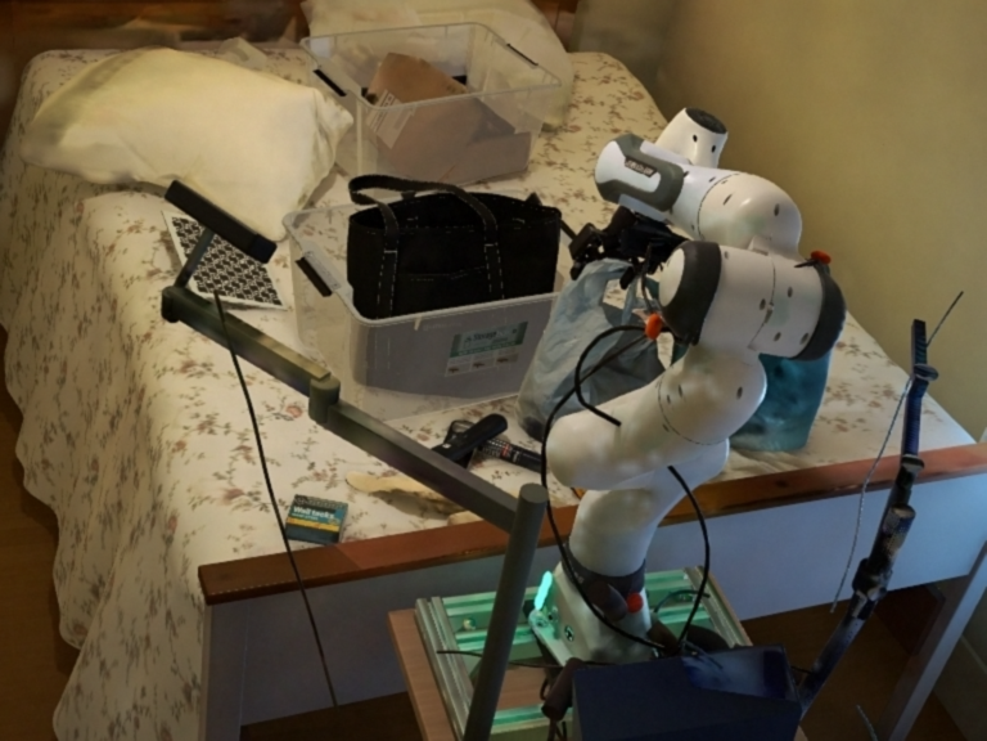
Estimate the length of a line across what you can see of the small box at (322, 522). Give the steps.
Actual size ≈ 9.2 cm
Endpoints: (288, 516), (344, 526)
Size in pixels = √((344 - 288)² + (526 - 516)²) = 57 px
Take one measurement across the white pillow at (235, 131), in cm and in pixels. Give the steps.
Actual size ≈ 61.7 cm
Endpoints: (69, 80), (334, 162)
Size in pixels = √((334 - 69)² + (162 - 80)²) = 277 px
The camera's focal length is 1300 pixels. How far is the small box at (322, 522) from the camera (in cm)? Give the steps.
Distance from the camera = focal length × actual size / size in pixels = 1300 × 9.2 / 57 = 209.8 cm
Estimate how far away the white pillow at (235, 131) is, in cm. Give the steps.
Distance from the camera = focal length × actual size / size in pixels = 1300 × 61.7 / 277 = 289.6 cm
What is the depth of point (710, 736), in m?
1.615
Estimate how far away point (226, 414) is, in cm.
231.1
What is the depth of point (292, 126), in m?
2.900
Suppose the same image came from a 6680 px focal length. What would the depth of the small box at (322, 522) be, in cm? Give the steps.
Distance from the camera = focal length × actual size / size in pixels = 6680 × 9.2 / 57 = 1078.2 cm
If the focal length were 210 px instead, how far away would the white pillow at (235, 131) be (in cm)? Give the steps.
Distance from the camera = focal length × actual size / size in pixels = 210 × 61.7 / 277 = 46.8 cm
